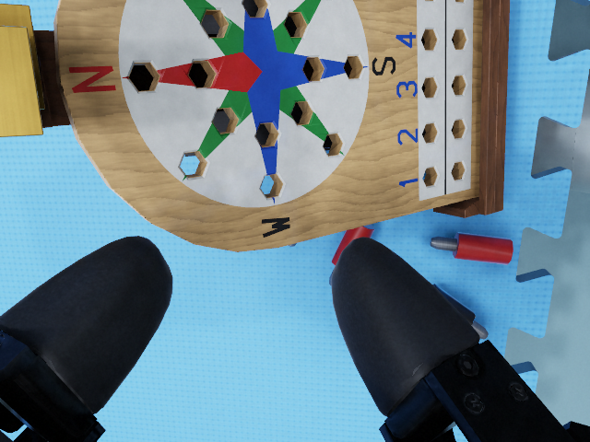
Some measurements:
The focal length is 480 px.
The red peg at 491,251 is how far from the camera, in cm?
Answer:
24.3 cm.
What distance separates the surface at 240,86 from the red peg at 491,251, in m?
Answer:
0.158 m.
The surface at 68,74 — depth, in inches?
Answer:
5.1 in.
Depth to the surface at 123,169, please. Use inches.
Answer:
5.6 in.
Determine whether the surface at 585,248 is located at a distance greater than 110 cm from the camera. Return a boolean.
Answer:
False
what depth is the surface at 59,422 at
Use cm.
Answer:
8.3 cm.
